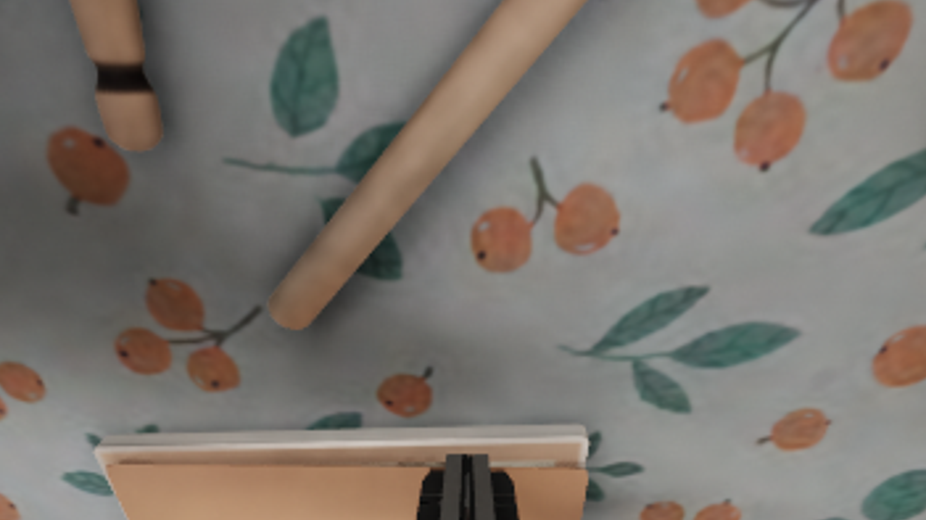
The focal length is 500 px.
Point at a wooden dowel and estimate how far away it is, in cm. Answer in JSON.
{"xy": [410, 157], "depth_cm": 14.4}
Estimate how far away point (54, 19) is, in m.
0.14
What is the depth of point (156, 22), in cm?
14.3
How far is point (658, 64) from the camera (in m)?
0.15
